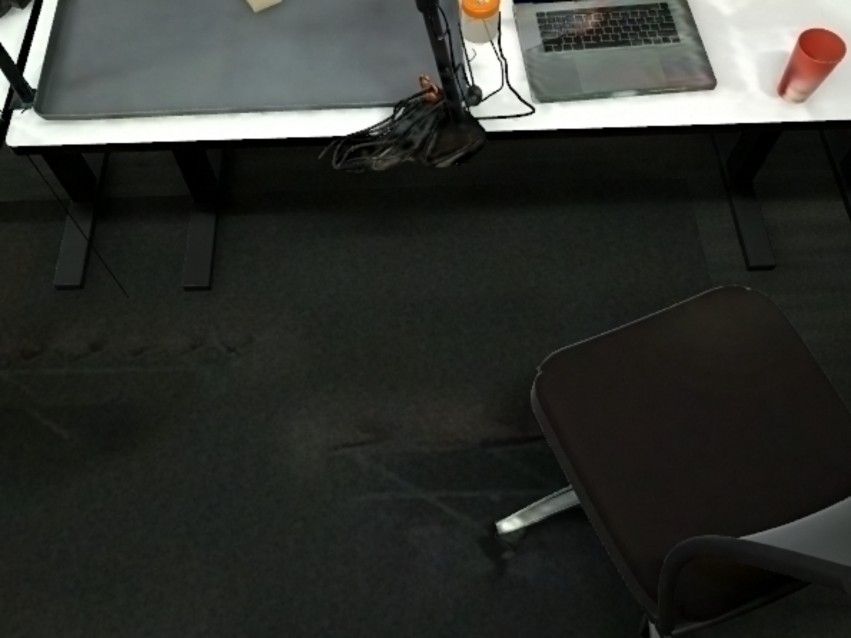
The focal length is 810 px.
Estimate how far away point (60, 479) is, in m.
1.916
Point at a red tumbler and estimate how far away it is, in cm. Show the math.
Location: (813, 63)
Edges: (793, 102), (829, 31)
Size in the image = √((829 − 793)² + (102 − 31)²) = 80 px
Physical size ≈ 13.6 cm
Depth = focal length × physical size / size in the image = 810 × 13.6 / 80 = 137.7 cm
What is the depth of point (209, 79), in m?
1.540
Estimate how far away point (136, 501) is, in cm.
189.1
